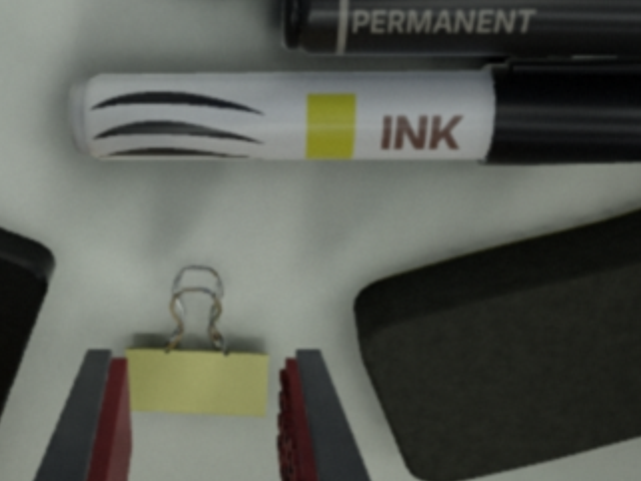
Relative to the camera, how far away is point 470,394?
0.667ft

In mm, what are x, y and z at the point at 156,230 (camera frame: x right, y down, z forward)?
(-41, -2, 196)

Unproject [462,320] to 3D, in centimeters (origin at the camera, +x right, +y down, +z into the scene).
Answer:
(3.2, 1.9, 19.1)

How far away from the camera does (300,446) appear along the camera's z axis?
0.127 metres

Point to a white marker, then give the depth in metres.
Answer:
(308, 100), 0.162 metres

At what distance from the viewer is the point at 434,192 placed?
19.5cm

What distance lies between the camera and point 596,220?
202 mm

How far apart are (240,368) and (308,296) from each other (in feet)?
0.086

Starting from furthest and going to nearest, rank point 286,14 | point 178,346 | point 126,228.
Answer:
point 178,346 > point 126,228 > point 286,14

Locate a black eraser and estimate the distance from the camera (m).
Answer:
(536, 314), 0.191 m

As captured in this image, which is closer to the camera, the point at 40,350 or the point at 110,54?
the point at 110,54

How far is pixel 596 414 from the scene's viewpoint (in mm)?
209

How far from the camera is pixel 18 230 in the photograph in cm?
19.3

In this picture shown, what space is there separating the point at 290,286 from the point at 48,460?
0.324 ft

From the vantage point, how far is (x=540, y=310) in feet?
0.624

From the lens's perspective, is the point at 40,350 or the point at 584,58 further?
the point at 40,350

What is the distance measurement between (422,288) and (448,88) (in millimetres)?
53

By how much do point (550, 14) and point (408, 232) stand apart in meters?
0.064

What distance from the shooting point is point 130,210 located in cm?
19.2

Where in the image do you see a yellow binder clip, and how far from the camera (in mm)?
[186,386], 210 mm
